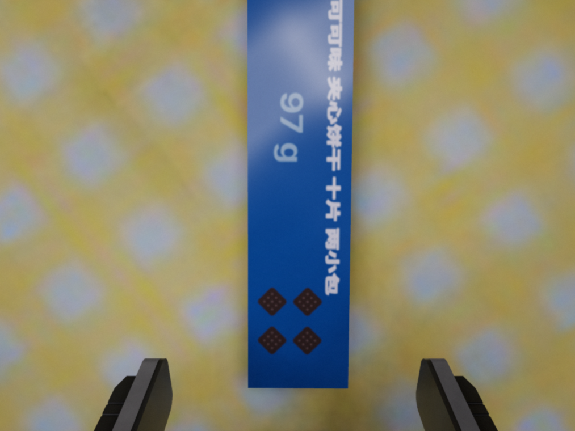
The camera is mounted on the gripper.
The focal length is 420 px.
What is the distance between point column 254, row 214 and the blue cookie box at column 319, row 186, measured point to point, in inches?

1.2in

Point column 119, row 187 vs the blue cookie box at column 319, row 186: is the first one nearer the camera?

No

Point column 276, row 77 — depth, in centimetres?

18.2cm

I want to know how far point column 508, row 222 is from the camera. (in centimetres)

23.3cm

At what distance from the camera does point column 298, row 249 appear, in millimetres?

187mm

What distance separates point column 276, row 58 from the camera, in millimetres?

181mm

